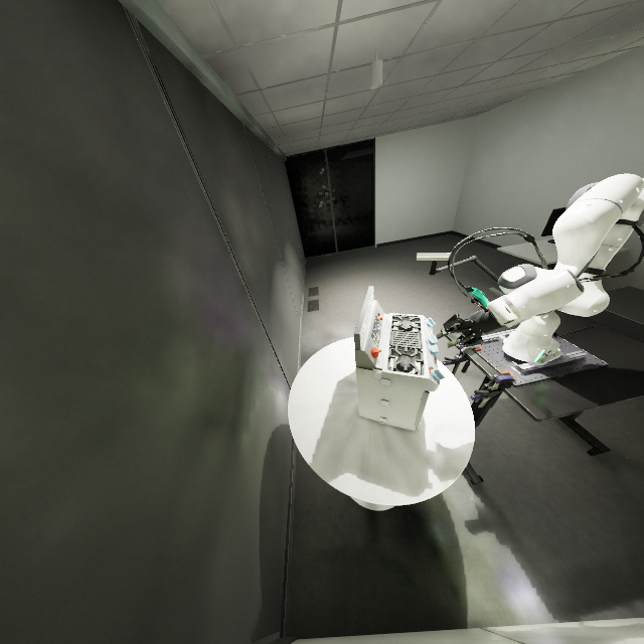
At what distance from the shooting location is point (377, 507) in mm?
1415

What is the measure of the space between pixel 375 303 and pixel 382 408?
1.529 ft

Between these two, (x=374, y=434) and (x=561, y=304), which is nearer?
(x=561, y=304)

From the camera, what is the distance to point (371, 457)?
79.7 cm

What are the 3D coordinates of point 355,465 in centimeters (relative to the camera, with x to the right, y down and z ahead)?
(13.8, 58.5, 78.3)

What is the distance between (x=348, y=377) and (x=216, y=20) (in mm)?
1981

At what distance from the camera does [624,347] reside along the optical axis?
0.96 meters

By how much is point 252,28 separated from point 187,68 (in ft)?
1.37

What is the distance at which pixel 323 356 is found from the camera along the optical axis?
4.267 feet

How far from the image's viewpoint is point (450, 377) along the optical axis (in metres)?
1.03

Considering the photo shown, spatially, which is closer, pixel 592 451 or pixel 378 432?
pixel 378 432

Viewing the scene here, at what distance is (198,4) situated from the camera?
2.875ft

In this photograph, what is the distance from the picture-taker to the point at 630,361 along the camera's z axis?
904 mm

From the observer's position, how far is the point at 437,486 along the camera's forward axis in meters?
0.69

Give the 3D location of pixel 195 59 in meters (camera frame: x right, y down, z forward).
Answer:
(-0.712, -1.478, 1.083)

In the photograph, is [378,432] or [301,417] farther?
[301,417]

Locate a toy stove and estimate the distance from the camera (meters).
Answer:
(398,378), 0.683 meters

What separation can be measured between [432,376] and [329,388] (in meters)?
0.58
